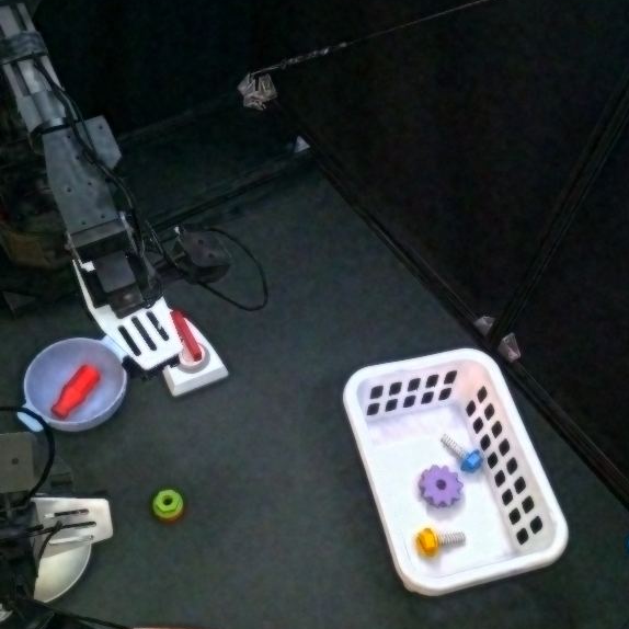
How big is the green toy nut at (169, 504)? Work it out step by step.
Real span ≈ 3.5 cm
Opposite edges: (153, 504), (183, 504)
Apparent span = 183 - 153 = 30 px
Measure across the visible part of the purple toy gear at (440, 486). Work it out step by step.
Real span ≈ 5.3 cm
Opposite edges: (421, 474), (458, 498)
Apparent span = √((458 - 421)² + (498 - 474)²) = 44 px
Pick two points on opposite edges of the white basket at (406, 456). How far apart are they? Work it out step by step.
Real span ≈ 27.5 cm
Opposite edges: (421, 357), (492, 580)
Apparent span = √((492 - 421)² + (580 - 357)²) = 234 px
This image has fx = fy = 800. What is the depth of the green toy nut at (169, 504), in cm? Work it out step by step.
Distance = focal length · real span / apparent span = 800 · 3.5 / 30 = 93.3 cm
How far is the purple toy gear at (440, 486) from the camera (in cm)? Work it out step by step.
Distance = focal length · real span / apparent span = 800 · 5.3 / 44 = 96.4 cm
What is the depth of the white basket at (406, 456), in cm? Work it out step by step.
Distance = focal length · real span / apparent span = 800 · 27.5 / 234 = 94.0 cm
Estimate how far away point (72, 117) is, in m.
0.68
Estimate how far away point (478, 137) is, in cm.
97.6
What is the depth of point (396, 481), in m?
1.01
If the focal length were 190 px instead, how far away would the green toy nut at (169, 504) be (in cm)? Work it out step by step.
Distance = focal length · real span / apparent span = 190 · 3.5 / 30 = 22.2 cm
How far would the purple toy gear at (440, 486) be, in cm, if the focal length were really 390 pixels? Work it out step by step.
Distance = focal length · real span / apparent span = 390 · 5.3 / 44 = 47.0 cm
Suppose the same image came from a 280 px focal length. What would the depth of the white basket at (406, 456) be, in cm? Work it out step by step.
Distance = focal length · real span / apparent span = 280 · 27.5 / 234 = 32.9 cm
